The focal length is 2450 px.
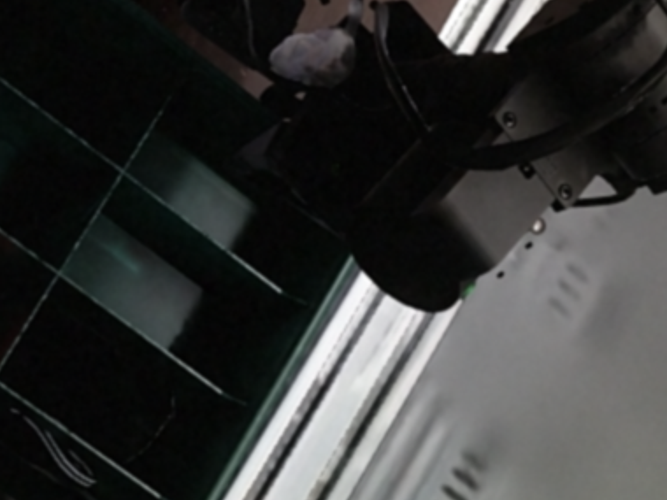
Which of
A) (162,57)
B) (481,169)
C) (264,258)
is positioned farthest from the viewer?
(264,258)

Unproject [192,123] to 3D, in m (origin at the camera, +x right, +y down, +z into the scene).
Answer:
(-0.070, -0.063, 1.215)

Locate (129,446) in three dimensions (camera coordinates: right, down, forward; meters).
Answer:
(-0.097, 0.093, 1.165)

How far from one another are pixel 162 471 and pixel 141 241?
0.381ft

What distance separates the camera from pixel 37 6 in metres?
1.185

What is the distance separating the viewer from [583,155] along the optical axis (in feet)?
3.304

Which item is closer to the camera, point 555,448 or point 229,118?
point 229,118

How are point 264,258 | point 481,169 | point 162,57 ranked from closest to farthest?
point 481,169
point 162,57
point 264,258

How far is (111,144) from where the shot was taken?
1198 mm

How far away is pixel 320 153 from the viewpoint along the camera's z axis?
1.079 metres

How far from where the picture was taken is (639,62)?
962mm

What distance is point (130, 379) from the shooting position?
1.162 metres

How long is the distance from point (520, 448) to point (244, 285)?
0.204 metres

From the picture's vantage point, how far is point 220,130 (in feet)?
3.959

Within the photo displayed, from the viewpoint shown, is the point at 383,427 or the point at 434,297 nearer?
the point at 434,297

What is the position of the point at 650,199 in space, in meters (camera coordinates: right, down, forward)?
(0.177, -0.028, 1.371)

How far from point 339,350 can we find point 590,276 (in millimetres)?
156

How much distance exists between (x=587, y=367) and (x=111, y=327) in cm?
30.4

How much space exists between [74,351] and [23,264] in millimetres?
48

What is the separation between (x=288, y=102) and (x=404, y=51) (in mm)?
88

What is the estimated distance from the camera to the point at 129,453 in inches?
46.03

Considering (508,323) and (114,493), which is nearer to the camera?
(114,493)

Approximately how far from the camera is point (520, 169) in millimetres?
987
